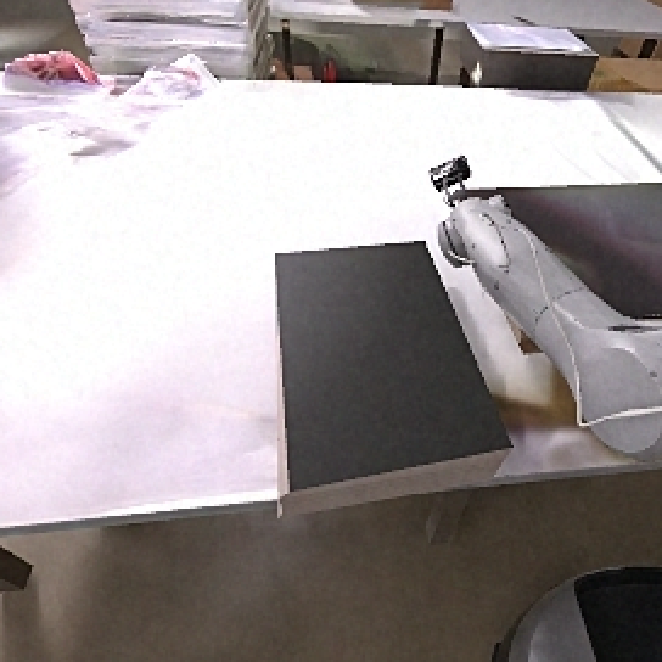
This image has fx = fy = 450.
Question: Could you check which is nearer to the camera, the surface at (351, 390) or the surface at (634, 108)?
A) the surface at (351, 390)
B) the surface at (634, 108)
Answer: A)

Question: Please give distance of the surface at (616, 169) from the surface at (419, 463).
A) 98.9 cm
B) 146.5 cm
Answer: A)

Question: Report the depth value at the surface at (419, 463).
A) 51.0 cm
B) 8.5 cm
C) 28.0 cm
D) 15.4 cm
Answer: A)

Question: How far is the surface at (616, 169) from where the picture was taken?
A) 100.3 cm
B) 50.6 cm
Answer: A)

